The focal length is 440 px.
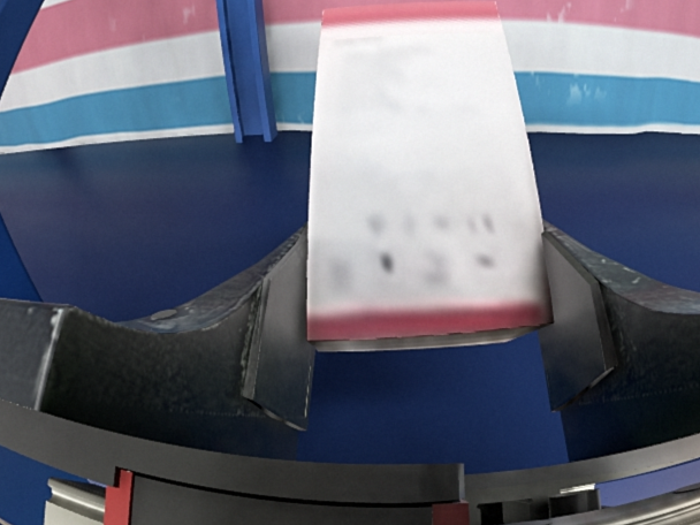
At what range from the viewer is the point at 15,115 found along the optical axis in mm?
559

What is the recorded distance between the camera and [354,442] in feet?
0.613

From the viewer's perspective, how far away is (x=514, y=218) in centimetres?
12.2

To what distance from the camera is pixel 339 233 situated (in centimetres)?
12.9

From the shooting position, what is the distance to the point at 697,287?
0.749 feet

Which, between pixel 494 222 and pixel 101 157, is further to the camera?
pixel 101 157

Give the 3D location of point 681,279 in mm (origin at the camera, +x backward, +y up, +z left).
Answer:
(-237, -19, -219)

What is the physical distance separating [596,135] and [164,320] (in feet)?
1.676

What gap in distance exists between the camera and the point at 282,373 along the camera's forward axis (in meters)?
0.108

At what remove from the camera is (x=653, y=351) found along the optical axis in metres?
0.063

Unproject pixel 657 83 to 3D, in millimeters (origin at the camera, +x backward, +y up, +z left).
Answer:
(-411, 208, -372)

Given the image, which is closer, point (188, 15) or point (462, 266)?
point (462, 266)

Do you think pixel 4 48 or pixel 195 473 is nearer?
pixel 195 473

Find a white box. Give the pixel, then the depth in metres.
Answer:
(405,172), 0.131 metres

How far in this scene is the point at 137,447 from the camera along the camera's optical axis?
0.034 meters

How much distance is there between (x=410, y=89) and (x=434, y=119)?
0.014m

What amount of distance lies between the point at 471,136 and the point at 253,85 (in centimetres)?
41.1

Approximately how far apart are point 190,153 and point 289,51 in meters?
0.164
